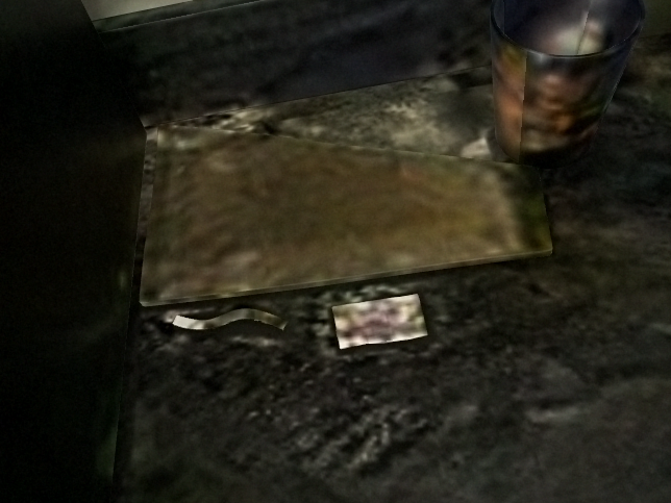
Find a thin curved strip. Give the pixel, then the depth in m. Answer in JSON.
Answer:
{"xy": [276, 322], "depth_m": 0.424}

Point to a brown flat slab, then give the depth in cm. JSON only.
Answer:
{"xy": [368, 204], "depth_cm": 46.6}

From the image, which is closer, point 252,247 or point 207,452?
point 207,452

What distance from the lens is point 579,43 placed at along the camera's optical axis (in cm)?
45.8

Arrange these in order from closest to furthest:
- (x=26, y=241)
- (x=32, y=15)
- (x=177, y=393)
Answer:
(x=26, y=241) → (x=32, y=15) → (x=177, y=393)

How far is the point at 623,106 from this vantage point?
1.641ft

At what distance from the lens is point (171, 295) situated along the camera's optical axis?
1.447 feet

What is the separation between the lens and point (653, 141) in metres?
0.478

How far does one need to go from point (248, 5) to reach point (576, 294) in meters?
0.304

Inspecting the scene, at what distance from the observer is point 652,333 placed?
0.395m

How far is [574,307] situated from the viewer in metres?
0.410

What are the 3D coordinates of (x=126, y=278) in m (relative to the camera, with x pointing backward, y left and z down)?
(-0.437, 0.146, 0.019)

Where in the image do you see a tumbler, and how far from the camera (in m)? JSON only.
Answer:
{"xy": [578, 21], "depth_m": 0.448}

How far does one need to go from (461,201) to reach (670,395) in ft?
0.565

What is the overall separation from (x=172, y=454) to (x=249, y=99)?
0.979 ft

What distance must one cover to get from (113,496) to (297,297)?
0.169 meters

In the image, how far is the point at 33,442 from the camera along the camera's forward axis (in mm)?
289

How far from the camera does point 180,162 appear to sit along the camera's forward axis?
1.684 feet

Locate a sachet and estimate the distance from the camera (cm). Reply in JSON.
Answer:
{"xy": [395, 321], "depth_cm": 41.5}

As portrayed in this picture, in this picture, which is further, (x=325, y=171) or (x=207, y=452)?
(x=325, y=171)

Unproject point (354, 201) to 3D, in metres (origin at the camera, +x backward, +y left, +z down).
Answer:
(-0.469, -0.013, -0.037)
